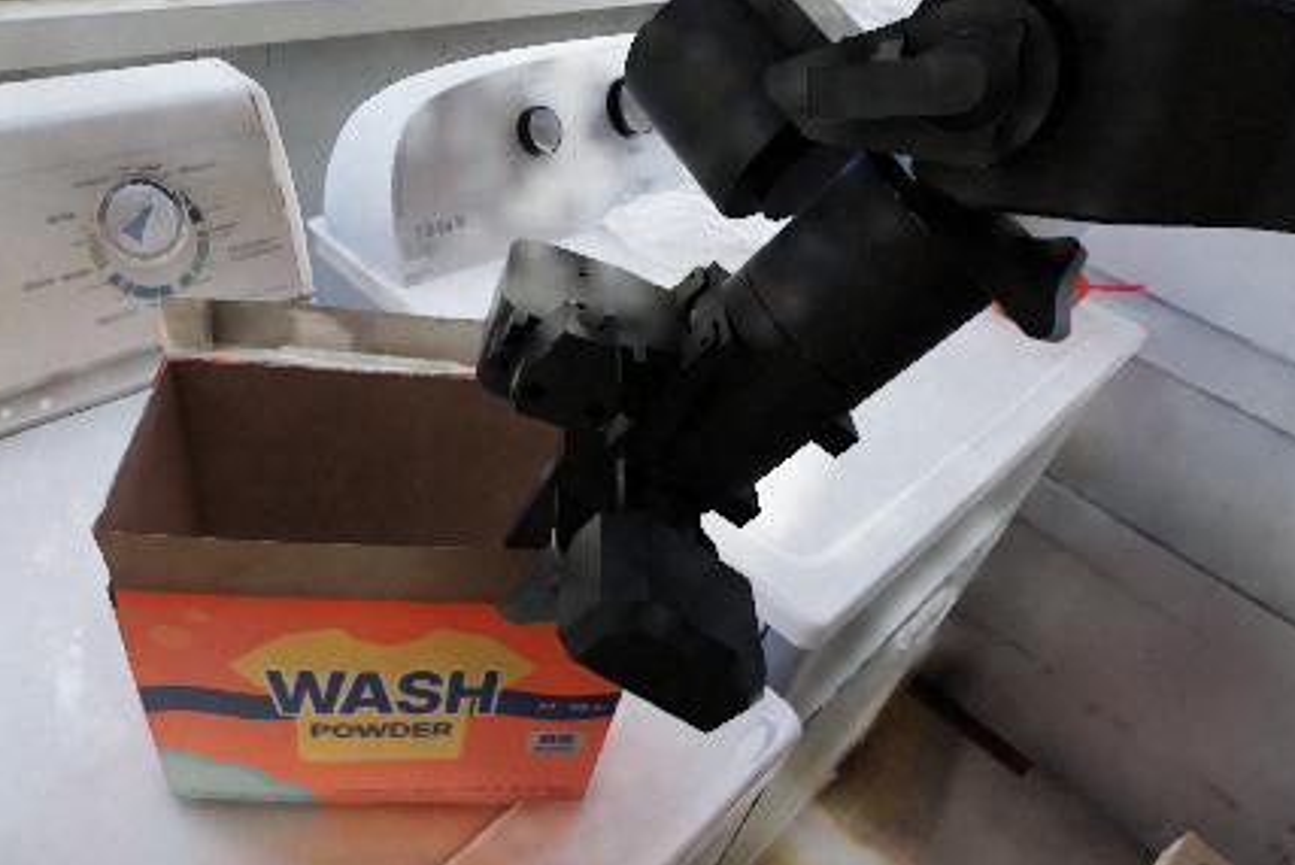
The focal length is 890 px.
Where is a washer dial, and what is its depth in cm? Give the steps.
Location: (131, 217)
Opposite edges: (141, 185), (141, 254)
Apparent span = 254 - 185 = 69 px
True span: about 5.1 cm
Distance = focal length * true span / apparent span = 890 * 5.1 / 69 = 65.8 cm
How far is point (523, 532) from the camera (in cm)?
36.1
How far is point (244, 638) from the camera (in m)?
0.371
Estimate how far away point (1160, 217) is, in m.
0.180
